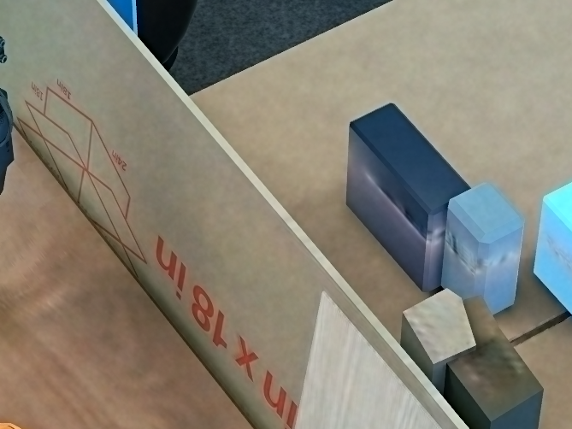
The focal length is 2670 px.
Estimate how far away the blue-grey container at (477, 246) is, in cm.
145.6
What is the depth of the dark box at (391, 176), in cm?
148.9
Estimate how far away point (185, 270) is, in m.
1.544
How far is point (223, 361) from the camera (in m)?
1.547
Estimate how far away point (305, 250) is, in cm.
140.5
